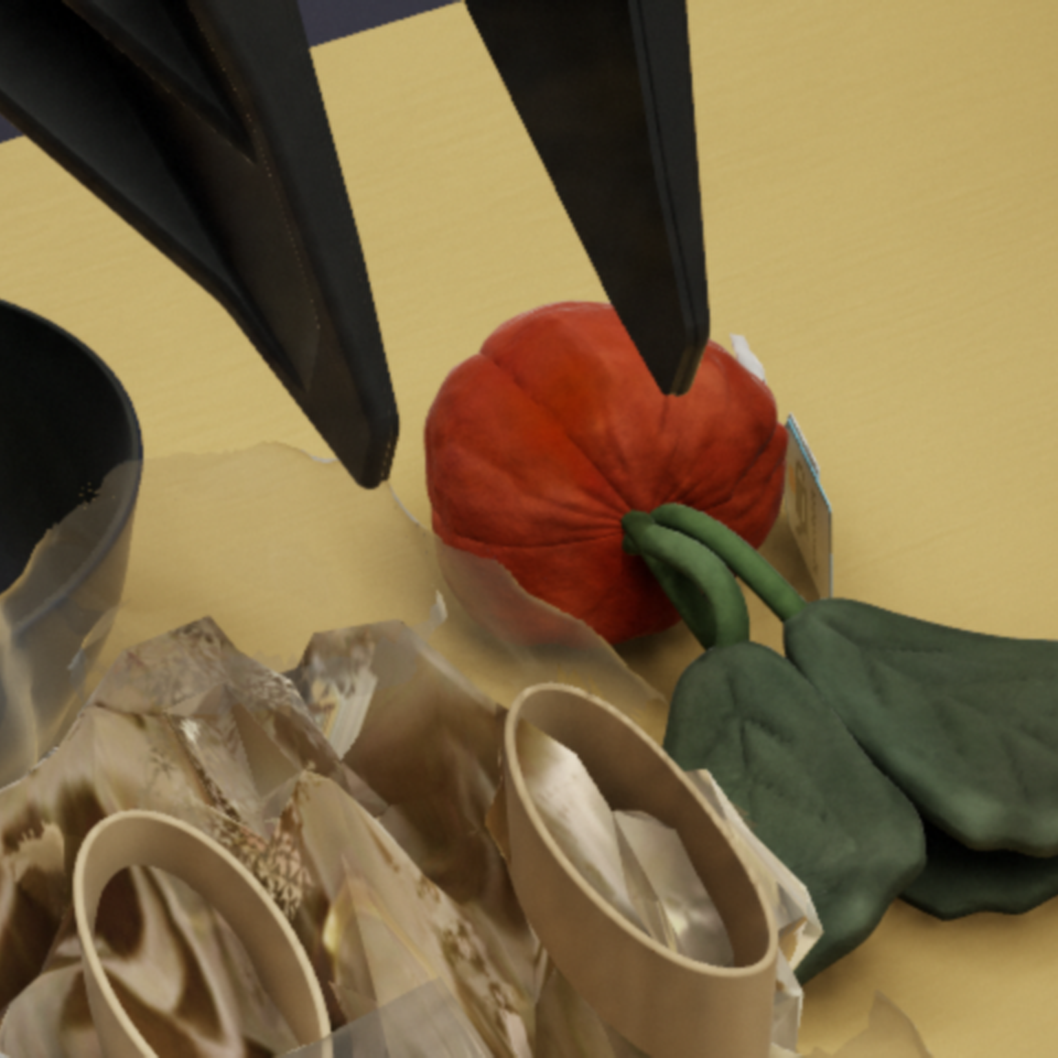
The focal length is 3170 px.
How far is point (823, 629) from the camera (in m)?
0.664
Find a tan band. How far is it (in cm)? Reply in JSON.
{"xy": [624, 772], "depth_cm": 36.3}
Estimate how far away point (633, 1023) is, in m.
0.338
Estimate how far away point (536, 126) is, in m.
0.362
